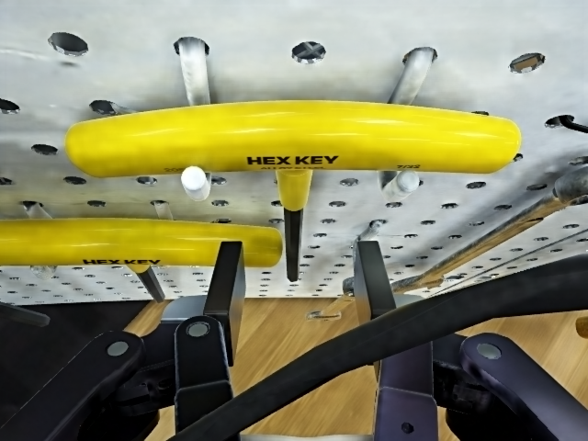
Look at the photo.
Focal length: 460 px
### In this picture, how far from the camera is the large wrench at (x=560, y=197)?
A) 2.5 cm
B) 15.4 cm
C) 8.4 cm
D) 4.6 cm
B

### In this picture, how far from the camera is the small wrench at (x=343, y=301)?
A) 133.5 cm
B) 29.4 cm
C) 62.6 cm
B

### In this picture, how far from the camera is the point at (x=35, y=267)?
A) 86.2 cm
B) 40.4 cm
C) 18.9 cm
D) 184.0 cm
C

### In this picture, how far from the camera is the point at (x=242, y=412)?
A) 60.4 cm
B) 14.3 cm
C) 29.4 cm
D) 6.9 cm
D

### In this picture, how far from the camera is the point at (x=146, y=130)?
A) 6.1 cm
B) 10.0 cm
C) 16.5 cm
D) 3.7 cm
B

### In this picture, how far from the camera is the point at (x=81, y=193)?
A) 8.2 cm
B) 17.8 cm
B

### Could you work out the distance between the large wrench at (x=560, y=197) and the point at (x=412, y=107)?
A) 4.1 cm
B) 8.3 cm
B

